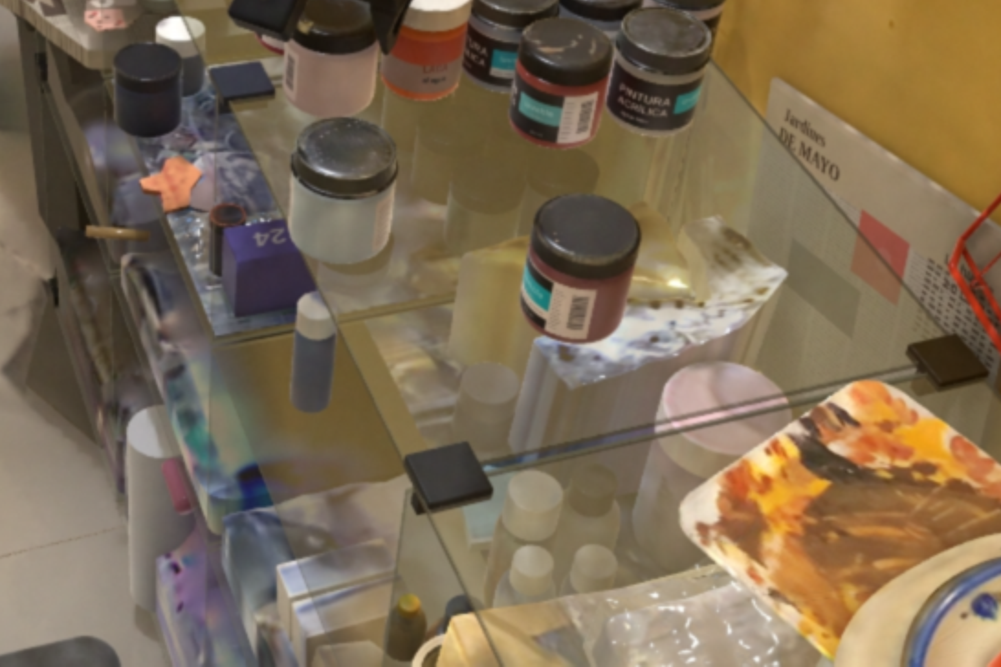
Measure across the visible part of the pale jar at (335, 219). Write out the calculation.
Actual size ≈ 6.8 cm
Edges: (288, 216), (390, 223)
Size in the image = √((390 - 288)² + (223 - 216)²) = 102 px
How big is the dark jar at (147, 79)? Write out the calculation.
Actual size ≈ 9.3 cm
Edges: (147, 42), (147, 137)
Size in the image = 137 - 42 = 95 px
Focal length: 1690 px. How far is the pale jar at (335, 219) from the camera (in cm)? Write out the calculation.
Depth = focal length × actual size / size in the image = 1690 × 6.8 / 102 = 112.7 cm
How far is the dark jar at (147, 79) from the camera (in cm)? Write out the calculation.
Depth = focal length × actual size / size in the image = 1690 × 9.3 / 95 = 165.4 cm
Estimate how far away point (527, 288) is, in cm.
108.3
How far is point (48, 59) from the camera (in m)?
2.123
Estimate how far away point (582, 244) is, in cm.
104.7
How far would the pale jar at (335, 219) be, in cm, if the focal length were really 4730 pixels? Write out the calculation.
Depth = focal length × actual size / size in the image = 4730 × 6.8 / 102 = 315.3 cm
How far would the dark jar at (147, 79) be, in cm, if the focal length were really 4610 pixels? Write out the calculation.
Depth = focal length × actual size / size in the image = 4610 × 9.3 / 95 = 451.3 cm
